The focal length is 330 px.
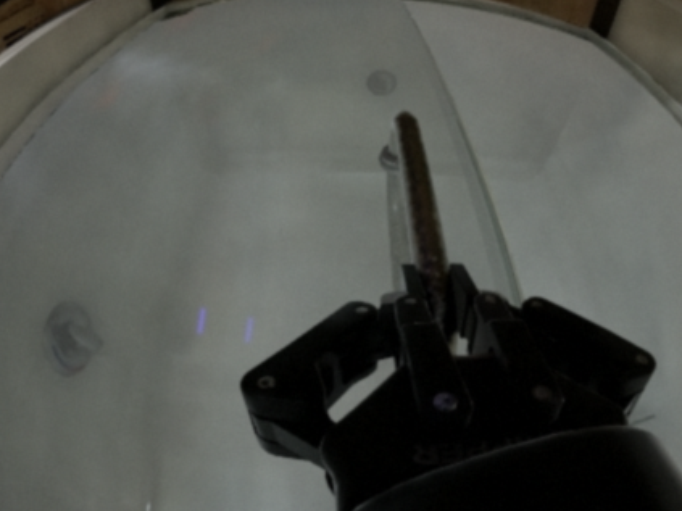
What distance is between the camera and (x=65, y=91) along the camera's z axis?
51.1 centimetres

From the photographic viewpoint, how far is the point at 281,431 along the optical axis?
0.260ft

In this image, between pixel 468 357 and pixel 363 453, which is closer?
pixel 363 453

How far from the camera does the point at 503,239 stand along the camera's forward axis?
239 mm

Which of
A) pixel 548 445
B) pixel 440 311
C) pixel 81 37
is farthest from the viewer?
pixel 81 37

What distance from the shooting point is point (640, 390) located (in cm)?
7.0

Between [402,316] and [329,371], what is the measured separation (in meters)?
0.031

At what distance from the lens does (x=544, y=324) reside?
105 mm

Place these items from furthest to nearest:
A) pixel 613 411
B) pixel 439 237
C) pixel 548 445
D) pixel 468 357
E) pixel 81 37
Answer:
1. pixel 81 37
2. pixel 439 237
3. pixel 468 357
4. pixel 613 411
5. pixel 548 445

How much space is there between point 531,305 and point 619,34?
50.13 inches

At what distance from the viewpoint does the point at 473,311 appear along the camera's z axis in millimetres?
123

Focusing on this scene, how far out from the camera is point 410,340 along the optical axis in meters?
0.092

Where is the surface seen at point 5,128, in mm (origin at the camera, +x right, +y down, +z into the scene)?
(-641, -244, 372)

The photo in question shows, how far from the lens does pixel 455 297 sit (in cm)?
14.8

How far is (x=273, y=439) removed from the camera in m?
0.084

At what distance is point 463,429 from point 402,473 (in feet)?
0.059

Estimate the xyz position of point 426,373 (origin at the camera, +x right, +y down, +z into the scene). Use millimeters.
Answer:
(21, 30, 78)

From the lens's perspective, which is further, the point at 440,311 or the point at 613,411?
the point at 440,311

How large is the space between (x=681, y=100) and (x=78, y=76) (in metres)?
1.541

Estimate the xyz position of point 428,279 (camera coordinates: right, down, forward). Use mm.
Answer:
(40, 11, 150)

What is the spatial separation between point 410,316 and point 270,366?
5.0cm

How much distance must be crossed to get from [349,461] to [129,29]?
112.4 cm

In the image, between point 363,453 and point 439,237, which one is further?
point 439,237
